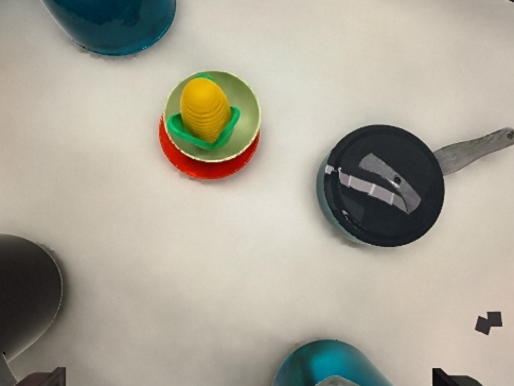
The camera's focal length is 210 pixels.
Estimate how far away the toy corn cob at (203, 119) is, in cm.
15.5
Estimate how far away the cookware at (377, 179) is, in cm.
18.9
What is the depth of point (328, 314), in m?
0.21
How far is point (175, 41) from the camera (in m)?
0.23
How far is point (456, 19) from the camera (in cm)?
25.1
